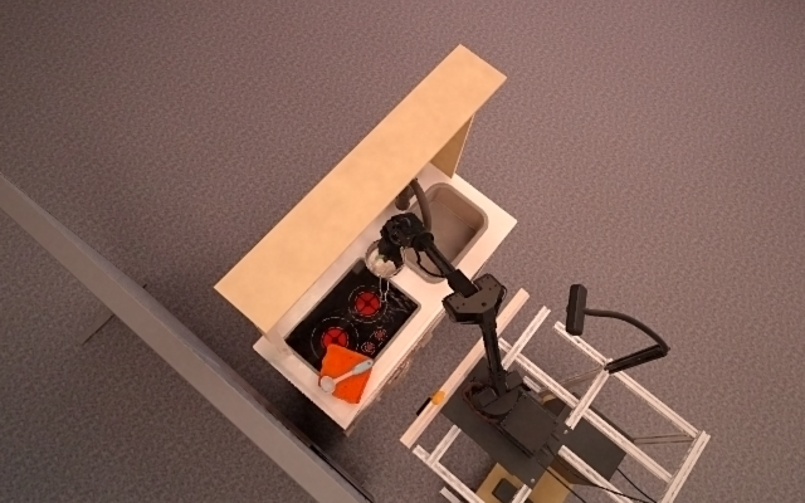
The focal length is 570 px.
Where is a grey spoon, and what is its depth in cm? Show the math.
Pixel: (362, 366)
Endpoints: (320, 388), (372, 362)
Apparent span = √((372 − 320)² + (388 − 362)²) = 58 px
True span ≈ 12.8 cm
Depth = focal length × true span ÷ apparent span = 570 × 12.8 ÷ 58 = 125.8 cm
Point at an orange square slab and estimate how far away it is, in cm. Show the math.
Pixel: (344, 361)
Endpoints: (331, 343), (346, 373)
Apparent span = √((346 − 331)² + (373 − 343)²) = 34 px
True span ≈ 7.5 cm
Depth = focal length × true span ÷ apparent span = 570 × 7.5 ÷ 34 = 125.7 cm
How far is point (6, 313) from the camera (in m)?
1.904
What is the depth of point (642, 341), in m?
2.036
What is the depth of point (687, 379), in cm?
200.2
